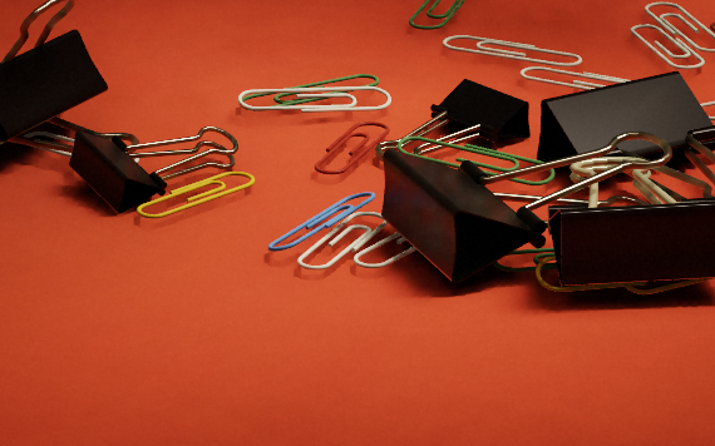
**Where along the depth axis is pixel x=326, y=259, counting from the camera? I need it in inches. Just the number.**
22.5

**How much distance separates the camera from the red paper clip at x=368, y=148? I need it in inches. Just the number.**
24.2

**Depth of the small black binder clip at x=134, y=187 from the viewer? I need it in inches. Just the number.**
23.5

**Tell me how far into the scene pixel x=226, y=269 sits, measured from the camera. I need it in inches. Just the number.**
22.4

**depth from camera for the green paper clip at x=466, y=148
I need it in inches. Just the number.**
23.9

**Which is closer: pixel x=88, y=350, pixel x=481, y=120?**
pixel x=88, y=350

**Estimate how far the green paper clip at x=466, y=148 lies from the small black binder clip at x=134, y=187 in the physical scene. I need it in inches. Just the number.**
2.6

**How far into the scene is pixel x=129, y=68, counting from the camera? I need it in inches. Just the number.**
26.1

